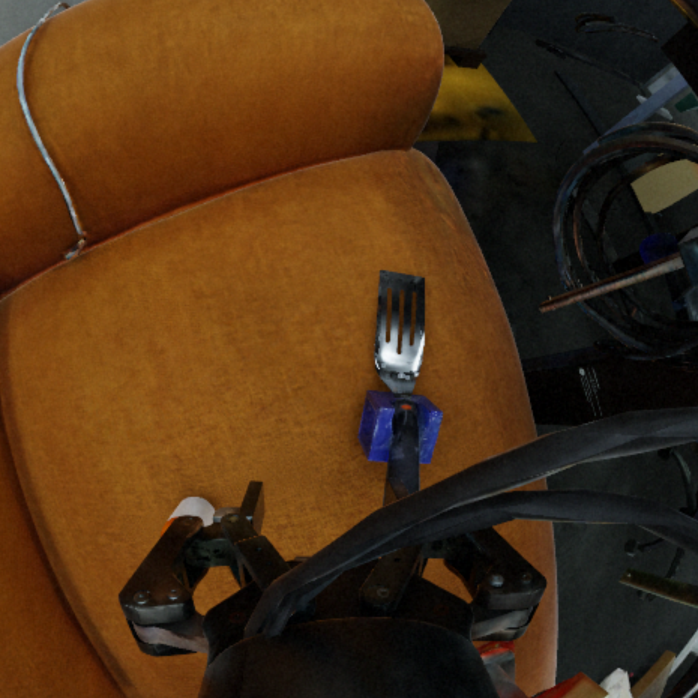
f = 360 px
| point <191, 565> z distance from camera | 4.9 in. |
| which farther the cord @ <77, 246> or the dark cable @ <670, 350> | The cord. |
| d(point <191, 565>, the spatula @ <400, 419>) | 6.6 in. |
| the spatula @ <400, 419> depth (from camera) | 9.8 in. |
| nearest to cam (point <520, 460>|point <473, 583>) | Point <520, 460>. |
